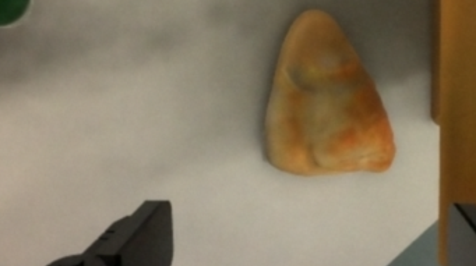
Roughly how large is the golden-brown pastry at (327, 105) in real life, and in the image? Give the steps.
Actual span: about 12.2 cm
Edges: (322, 11), (332, 174)
Apparent span = sqrt((332 - 322)^2 + (174 - 11)^2) = 163 px
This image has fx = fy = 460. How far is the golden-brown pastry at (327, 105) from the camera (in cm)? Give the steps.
Distance from the camera = focal length * actual span / apparent span = 460 * 12.2 / 163 = 34.4 cm
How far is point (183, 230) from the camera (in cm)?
32.3
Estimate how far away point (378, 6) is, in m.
0.37
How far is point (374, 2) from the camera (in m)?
0.36
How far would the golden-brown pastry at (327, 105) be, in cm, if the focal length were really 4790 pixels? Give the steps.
Distance from the camera = focal length * actual span / apparent span = 4790 * 12.2 / 163 = 358.5 cm
